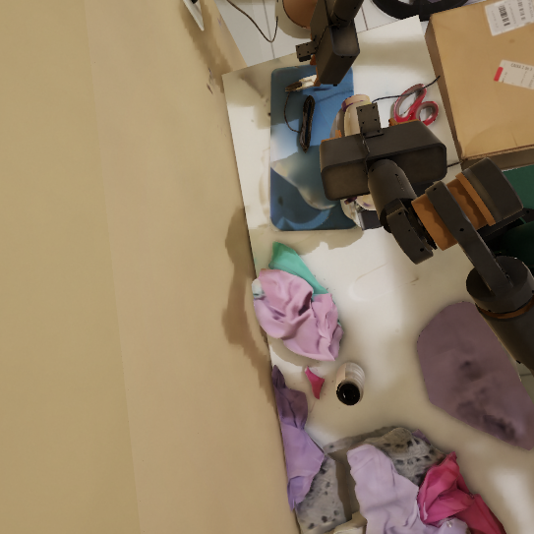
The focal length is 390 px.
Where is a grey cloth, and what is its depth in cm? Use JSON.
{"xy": [336, 504], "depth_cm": 70.3}
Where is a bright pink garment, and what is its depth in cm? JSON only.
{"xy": [444, 483], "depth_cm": 66.1}
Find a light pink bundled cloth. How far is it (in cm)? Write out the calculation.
Pixel: (276, 305)
Edge pixels: (252, 292), (342, 337)
Size in pixels = sqrt((342 - 252)^2 + (337 - 292)^2) = 101 px
Physical size: about 19.4 cm
Distance from the camera = focal length * physical size / size in pixels = 390 * 19.4 / 101 = 74.9 cm
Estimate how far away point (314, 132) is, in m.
0.839
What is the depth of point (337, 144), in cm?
51.2
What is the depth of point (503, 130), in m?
1.326
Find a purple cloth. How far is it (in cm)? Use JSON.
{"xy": [292, 425], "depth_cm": 73.9}
